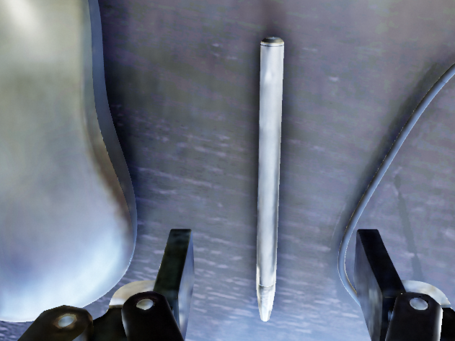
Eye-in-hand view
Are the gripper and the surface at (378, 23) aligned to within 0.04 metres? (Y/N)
N
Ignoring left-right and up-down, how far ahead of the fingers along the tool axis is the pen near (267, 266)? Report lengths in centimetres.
Around 4 centimetres
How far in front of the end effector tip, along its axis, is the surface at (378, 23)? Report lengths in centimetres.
Around 5 centimetres
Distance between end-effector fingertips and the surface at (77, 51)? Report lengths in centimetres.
Around 9 centimetres
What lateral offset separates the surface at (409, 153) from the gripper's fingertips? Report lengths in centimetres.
Right by 6 centimetres
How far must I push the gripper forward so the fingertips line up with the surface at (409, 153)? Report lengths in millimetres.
Around 51 millimetres
